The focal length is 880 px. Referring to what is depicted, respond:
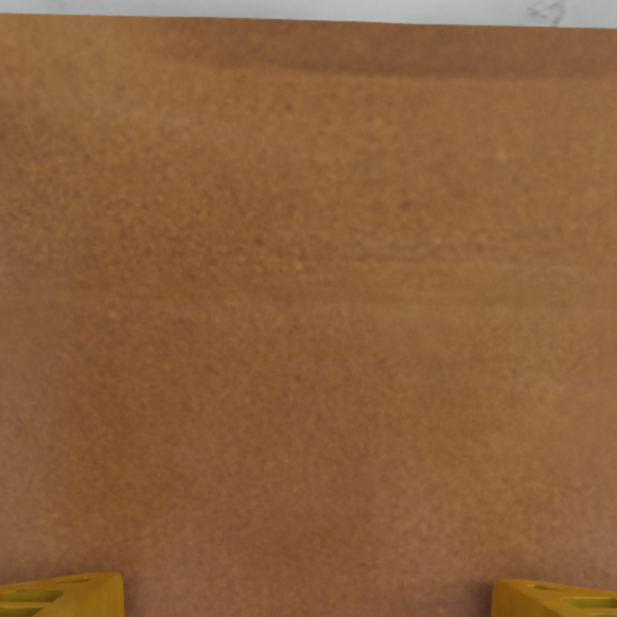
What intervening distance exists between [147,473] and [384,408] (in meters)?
0.047

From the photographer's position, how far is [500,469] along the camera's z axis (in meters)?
0.172

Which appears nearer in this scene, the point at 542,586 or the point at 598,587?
the point at 542,586

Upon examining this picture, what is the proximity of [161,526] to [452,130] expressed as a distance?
0.305 feet

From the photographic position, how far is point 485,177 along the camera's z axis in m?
0.157

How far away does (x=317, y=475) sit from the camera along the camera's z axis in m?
0.171

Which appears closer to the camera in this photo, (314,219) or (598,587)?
(314,219)

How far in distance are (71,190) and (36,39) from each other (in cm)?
2.6

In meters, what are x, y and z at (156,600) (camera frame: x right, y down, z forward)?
(-0.031, 0.059, 0.176)

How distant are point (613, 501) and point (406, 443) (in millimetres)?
43

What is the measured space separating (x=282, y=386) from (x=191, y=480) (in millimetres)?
26

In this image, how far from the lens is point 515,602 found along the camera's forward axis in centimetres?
15.3

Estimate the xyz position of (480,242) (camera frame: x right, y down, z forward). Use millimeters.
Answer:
(31, -12, 160)

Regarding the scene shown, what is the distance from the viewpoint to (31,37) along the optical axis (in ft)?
0.483

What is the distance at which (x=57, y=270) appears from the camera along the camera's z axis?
0.160m

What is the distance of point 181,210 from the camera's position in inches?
6.18

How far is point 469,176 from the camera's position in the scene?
0.514 feet

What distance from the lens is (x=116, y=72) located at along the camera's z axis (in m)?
0.149

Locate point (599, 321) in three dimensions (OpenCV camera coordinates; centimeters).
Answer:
(5.4, 0.3, 16.6)

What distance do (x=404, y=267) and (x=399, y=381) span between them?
2.2cm
